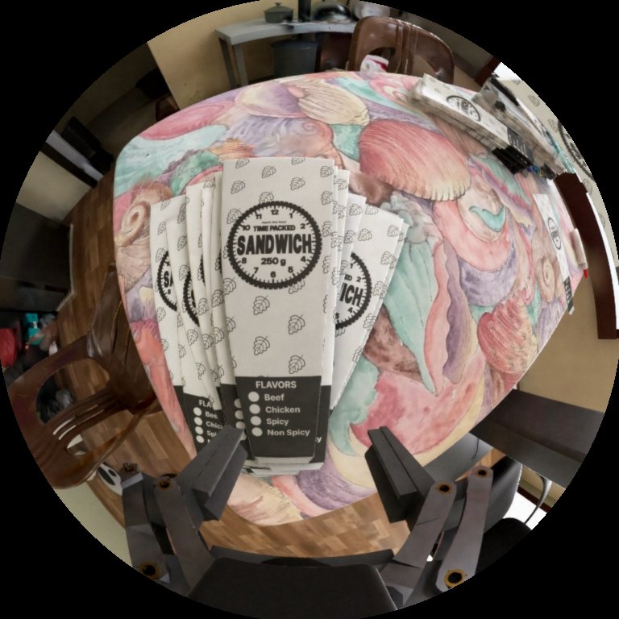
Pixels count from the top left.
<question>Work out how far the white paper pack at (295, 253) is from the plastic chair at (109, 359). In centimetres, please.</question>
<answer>Around 64.2 centimeters</answer>
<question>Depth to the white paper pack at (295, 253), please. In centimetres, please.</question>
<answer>Around 17.3 centimeters</answer>
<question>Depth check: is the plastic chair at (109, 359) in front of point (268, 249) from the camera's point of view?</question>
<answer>No</answer>
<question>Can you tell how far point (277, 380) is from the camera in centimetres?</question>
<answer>Around 16.7 centimeters</answer>
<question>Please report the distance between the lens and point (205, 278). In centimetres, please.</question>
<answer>Around 17.7 centimeters</answer>
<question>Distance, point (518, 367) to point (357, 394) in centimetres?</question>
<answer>Around 28.8 centimeters</answer>
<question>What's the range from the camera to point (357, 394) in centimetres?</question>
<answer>Around 19.8 centimeters</answer>
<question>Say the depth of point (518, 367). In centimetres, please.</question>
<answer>Around 22.0 centimeters</answer>
